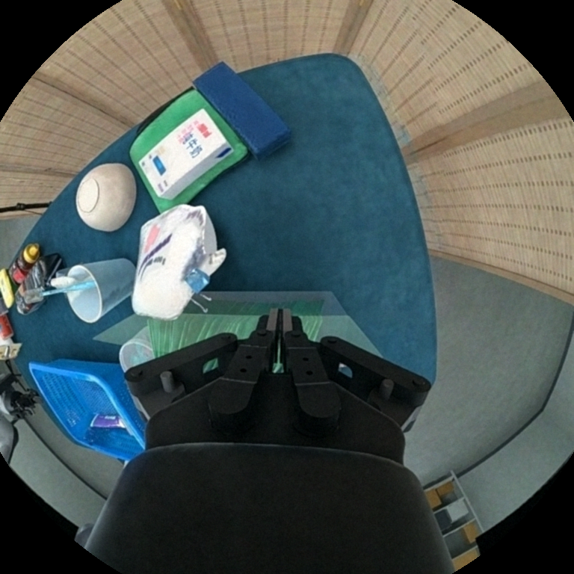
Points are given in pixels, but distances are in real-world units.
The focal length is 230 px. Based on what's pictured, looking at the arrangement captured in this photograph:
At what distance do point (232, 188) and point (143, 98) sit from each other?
910 millimetres

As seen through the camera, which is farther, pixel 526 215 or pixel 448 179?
pixel 448 179

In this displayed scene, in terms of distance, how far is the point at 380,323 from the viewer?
1.141 ft

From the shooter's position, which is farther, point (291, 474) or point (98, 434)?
point (98, 434)

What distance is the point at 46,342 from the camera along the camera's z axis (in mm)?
362

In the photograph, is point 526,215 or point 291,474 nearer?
point 291,474

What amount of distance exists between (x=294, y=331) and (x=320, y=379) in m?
0.04

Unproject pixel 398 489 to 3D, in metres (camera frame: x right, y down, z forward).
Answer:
(0.017, 0.031, 0.022)

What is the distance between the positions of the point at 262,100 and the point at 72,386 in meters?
0.77

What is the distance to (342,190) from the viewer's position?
0.29 metres

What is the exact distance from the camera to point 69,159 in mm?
669

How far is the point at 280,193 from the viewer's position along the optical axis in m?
0.29

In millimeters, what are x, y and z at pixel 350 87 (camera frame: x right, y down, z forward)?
(98, -306, 244)

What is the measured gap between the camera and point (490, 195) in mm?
432

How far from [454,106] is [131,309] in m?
0.89

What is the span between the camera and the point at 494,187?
1.321 feet

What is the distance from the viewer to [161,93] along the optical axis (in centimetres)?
61.2
